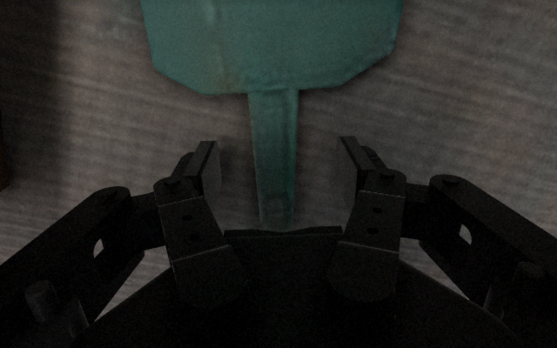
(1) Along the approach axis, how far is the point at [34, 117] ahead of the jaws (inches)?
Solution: About 1.0in along the axis.
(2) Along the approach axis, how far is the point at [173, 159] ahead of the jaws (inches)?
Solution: About 1.0in along the axis.
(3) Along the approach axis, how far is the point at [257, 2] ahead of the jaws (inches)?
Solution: About 0.6in along the axis.
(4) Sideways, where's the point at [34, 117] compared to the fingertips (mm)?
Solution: Something like 118mm to the left.
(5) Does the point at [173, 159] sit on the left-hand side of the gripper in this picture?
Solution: yes
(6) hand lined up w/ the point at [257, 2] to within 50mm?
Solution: no
